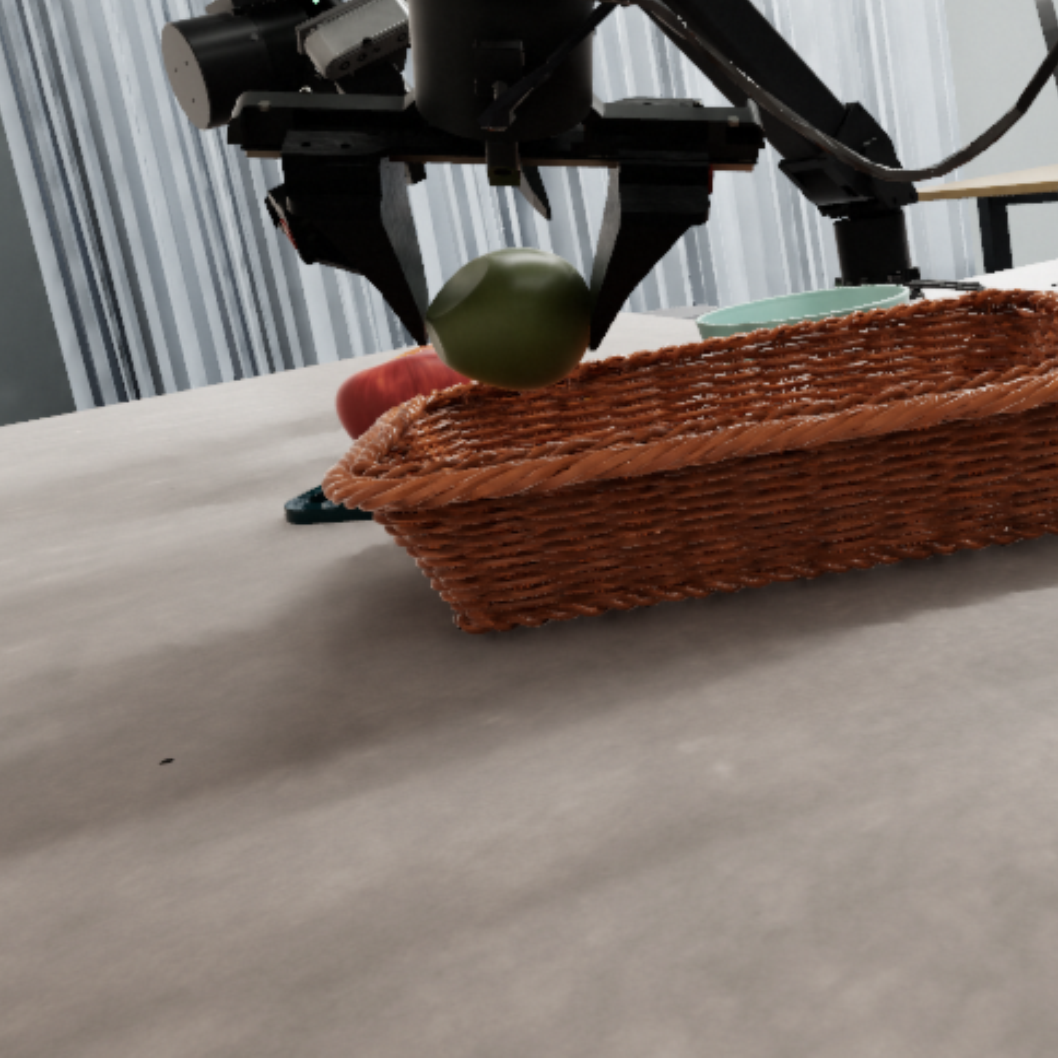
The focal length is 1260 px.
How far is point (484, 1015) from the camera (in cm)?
22.7
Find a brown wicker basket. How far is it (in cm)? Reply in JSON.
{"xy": [927, 473], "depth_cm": 41.1}
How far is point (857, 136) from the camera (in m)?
1.012
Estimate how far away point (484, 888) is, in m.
0.270
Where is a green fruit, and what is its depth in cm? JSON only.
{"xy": [523, 326], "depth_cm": 43.1}
